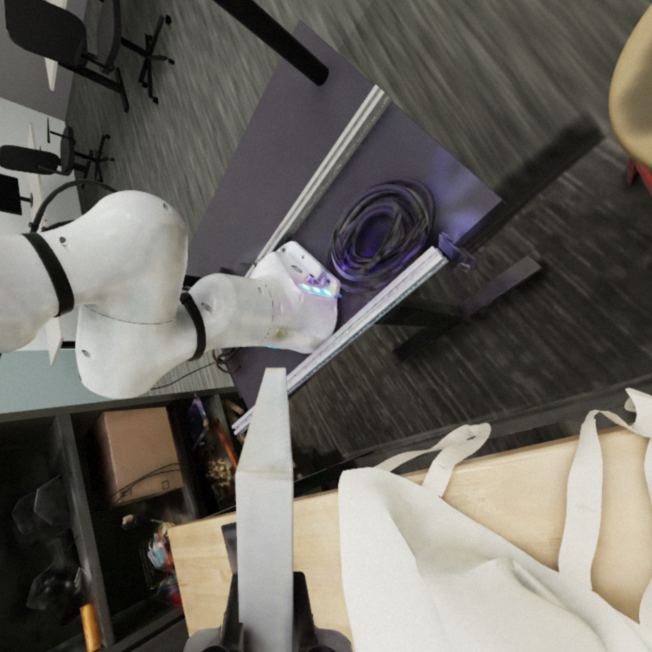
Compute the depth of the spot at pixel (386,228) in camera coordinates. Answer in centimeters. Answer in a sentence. From the viewpoint of this photo, the spot at pixel (386,228) is 57.7 cm away.
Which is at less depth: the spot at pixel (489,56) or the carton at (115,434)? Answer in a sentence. When the spot at pixel (489,56) and the carton at (115,434) are compared by distance to the camera, the closer is the carton at (115,434).
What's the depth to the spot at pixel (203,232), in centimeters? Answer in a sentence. The depth of the spot at pixel (203,232) is 89.6 cm.
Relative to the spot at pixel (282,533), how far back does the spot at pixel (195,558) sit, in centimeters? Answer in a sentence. Relative to the camera, the spot at pixel (195,558) is deeper than the spot at pixel (282,533) by 61.2 cm.
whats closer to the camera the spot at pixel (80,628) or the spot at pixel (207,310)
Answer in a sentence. The nearer to the camera, of the spot at pixel (80,628) and the spot at pixel (207,310), is the spot at pixel (207,310).
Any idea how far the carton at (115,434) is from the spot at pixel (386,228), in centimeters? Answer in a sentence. As the crow flies, the carton at (115,434) to the spot at pixel (386,228) is 116.8 cm.
